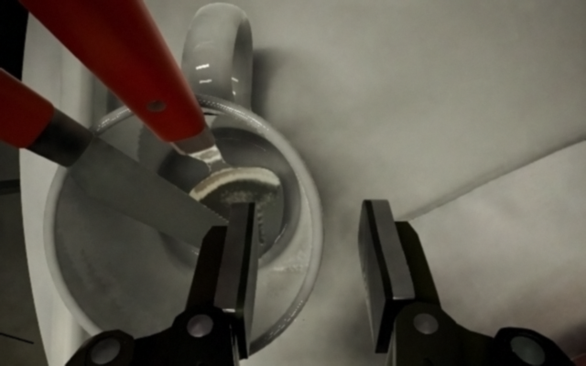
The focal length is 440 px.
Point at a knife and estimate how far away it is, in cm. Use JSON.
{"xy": [112, 180], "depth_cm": 13.5}
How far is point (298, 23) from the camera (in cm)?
21.7
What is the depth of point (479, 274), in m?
0.22
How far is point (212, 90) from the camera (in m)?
0.14
